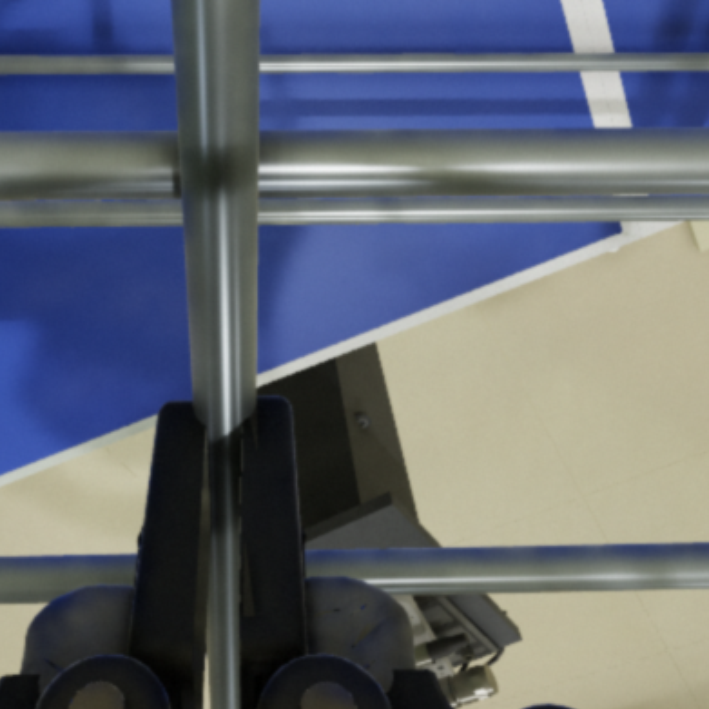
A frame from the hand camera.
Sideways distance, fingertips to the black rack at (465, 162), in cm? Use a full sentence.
Lining my fingers up with the black rack at (465, 162) takes a sideways move of 2.9 centimeters right.
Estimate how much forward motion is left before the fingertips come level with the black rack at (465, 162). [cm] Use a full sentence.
To be level with the black rack at (465, 162), the gripper must still advance 0.6 centimeters.
